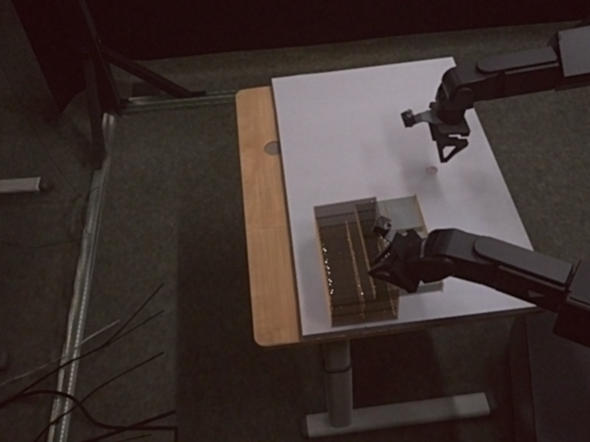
Question: How much further away from here is the spot at [25, 339] than the spot at [319, 131]? I need it in m. Answer in a sentence.
Answer: The range offset of the spot at [25, 339] beyond the spot at [319, 131] is 0.38 m.

Question: Identify the one closer to the camera: the spot at [422, 433] or the spot at [431, 44]. Answer in a sentence.
Answer: Between the spot at [422, 433] and the spot at [431, 44], the lens is nearest to the spot at [422, 433].

Question: I'd like the distance from the camera to the spot at [45, 175]. I need it in m. Answer in a sentence.
Answer: The estimated depth of the spot at [45, 175] from the camera is 2.45 m.

Question: How far away from the viewer does the spot at [63, 37] sit? I need it in m. Answer in a sentence.
Answer: Relative to the camera, the spot at [63, 37] sits at a depth of 2.40 m.

